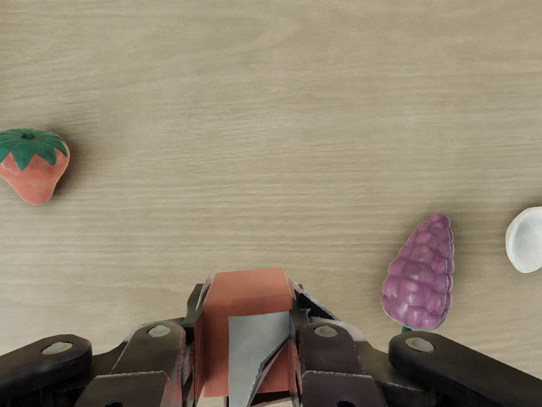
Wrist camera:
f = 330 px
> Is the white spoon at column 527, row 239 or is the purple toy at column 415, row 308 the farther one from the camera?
white spoon
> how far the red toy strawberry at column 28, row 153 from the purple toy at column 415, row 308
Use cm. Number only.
25.0
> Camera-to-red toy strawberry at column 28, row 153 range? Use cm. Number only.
19.3
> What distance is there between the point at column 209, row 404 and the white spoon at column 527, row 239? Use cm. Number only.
26.6
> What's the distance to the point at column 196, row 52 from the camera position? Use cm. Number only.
23.2
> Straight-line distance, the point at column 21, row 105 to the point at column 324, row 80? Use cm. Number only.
21.7
